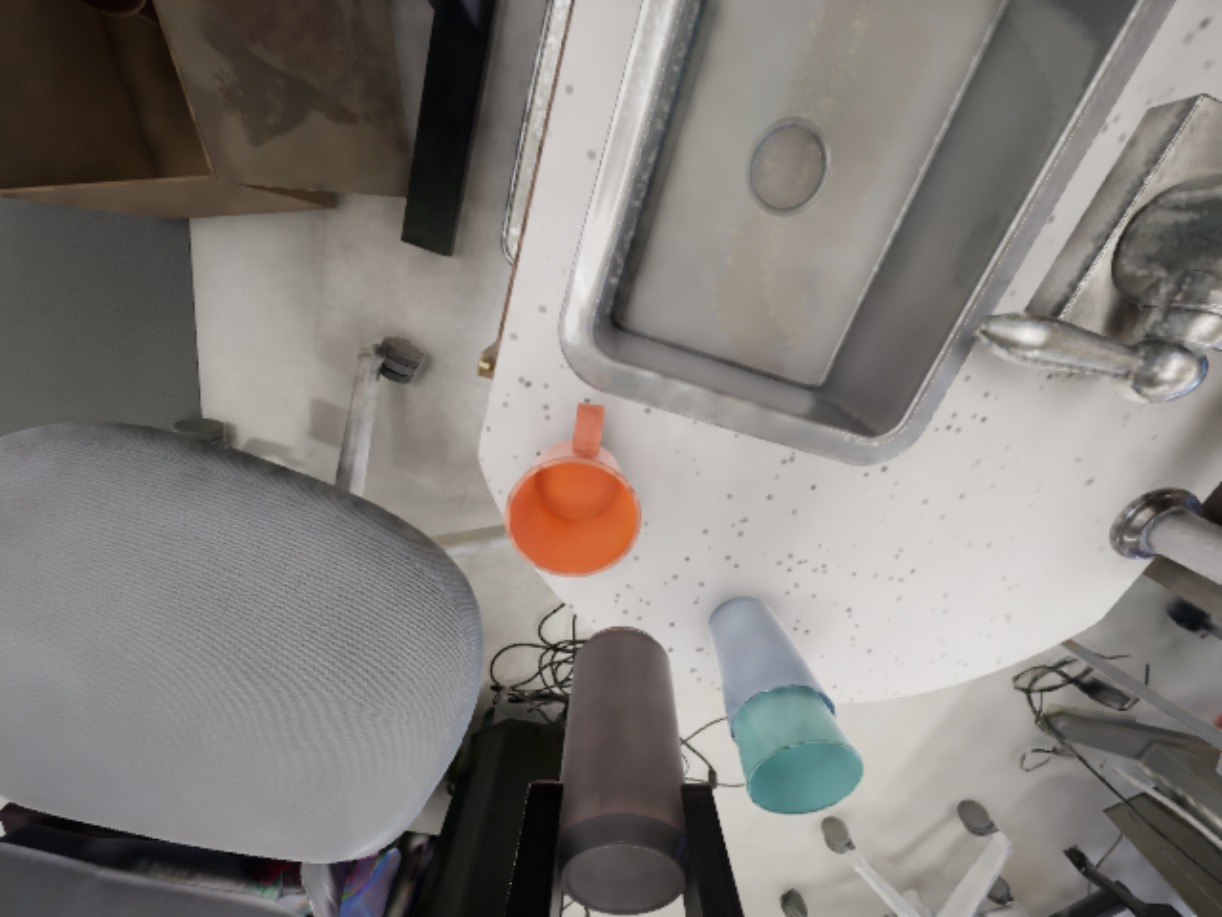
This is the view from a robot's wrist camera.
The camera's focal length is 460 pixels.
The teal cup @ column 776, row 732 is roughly 4.3 cm across.
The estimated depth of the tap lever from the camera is 17.4 cm.
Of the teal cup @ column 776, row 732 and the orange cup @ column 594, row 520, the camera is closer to the teal cup.
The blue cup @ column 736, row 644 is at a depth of 23.5 cm.
